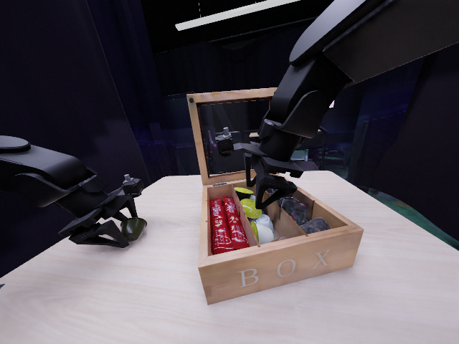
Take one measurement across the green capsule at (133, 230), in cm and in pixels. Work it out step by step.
Physical size ≈ 5.1 cm
Endpoints: (133, 217), (133, 240)
Size in pixels = 240 - 217 = 23 px
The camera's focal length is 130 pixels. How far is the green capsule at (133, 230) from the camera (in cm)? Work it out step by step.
Depth = focal length · physical size / size in pixels = 130 · 5.1 / 23 = 28.8 cm
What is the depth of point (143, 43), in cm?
132.5
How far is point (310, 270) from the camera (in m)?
0.195
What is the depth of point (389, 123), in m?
1.051
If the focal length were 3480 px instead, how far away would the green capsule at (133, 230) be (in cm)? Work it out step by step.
Depth = focal length · physical size / size in pixels = 3480 · 5.1 / 23 = 771.7 cm
